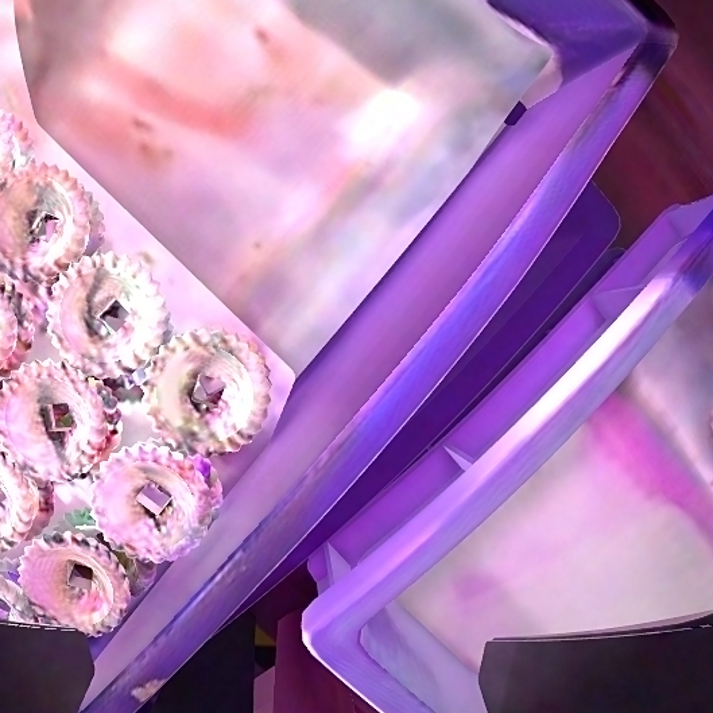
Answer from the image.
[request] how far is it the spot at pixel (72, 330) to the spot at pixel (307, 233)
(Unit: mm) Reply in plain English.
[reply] In the real scene, the spot at pixel (72, 330) and the spot at pixel (307, 233) are separated by 156 millimetres, point to point.
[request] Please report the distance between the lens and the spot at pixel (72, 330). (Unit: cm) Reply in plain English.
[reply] The spot at pixel (72, 330) appears at a camera distance of 26.2 centimetres.
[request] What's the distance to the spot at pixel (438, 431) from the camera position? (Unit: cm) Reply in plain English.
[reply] The z-distance from the camera to the spot at pixel (438, 431) is 37.0 centimetres.
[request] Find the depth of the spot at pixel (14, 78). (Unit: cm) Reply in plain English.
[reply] The distance between the lens and the spot at pixel (14, 78) is 29.0 centimetres.
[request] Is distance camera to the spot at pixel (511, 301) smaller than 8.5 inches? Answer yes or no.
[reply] no
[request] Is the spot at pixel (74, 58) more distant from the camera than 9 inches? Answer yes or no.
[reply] yes
